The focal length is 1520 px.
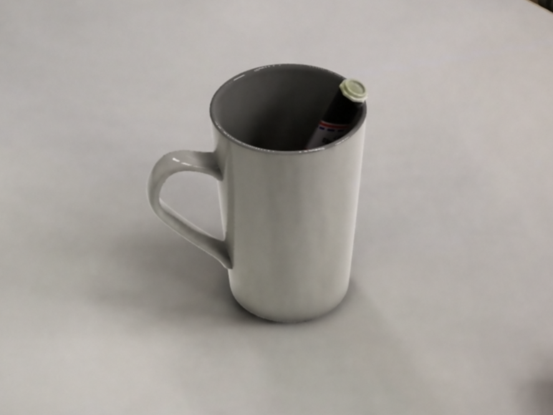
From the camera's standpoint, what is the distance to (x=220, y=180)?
2.710 feet

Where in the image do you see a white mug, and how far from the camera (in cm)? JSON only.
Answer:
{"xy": [279, 219], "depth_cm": 81.6}

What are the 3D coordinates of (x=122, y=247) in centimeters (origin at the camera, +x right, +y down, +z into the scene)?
(-9.4, 2.4, 92.5)

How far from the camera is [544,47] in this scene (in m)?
1.090

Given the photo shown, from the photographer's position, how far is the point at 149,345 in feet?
2.819

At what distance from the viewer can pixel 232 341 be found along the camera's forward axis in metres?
0.861

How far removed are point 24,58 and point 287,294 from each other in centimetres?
33.5

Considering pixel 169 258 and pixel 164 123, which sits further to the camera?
pixel 164 123

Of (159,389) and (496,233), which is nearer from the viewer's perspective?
(159,389)

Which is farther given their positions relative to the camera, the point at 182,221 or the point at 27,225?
the point at 27,225

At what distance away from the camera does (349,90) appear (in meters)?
0.801

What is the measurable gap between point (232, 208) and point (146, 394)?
11.2 cm

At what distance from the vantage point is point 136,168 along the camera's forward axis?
38.81 inches

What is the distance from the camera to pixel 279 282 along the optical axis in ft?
2.786

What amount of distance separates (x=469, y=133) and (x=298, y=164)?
0.824 ft

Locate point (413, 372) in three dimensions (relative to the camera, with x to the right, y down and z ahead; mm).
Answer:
(76, 91, 841)

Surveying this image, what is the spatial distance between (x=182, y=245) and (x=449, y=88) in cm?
24.2

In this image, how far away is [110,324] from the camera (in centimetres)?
87.3
